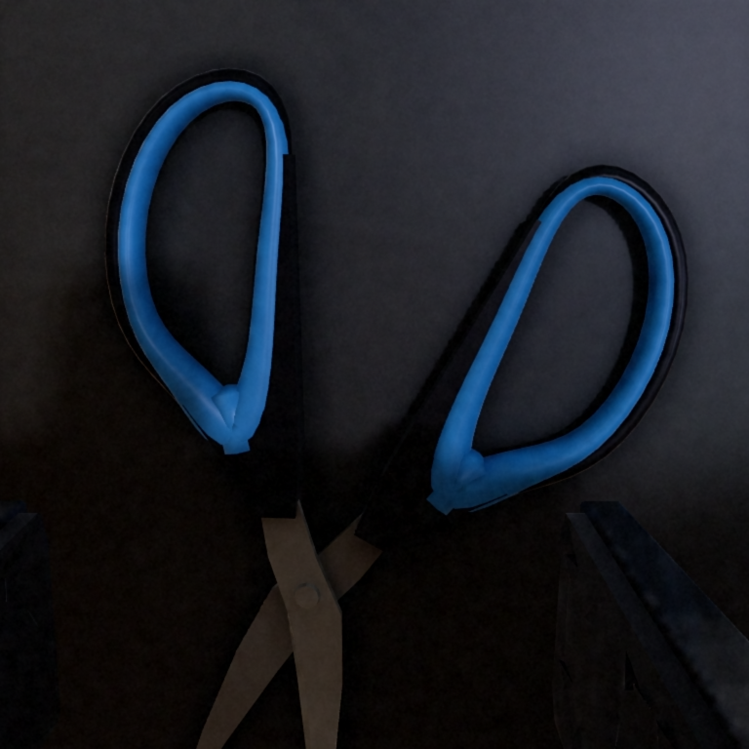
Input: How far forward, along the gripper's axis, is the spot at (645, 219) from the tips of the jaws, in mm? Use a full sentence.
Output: For the fingertips to be even with the spot at (645, 219), the arm must advance 61 millimeters.
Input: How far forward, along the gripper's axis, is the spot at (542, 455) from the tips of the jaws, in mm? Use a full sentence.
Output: For the fingertips to be even with the spot at (542, 455), the arm must advance 64 millimeters.
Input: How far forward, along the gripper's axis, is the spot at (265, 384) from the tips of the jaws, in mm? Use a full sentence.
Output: For the fingertips to be even with the spot at (265, 384), the arm must advance 68 millimeters.
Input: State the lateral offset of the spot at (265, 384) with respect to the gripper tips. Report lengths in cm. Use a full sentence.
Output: To line the gripper up with the spot at (265, 384), it needs to move 1.3 centimeters to the left.
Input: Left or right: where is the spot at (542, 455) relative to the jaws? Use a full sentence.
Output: To grasp the spot at (542, 455), the jaws have to slide right.
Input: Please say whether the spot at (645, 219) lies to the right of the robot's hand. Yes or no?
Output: yes
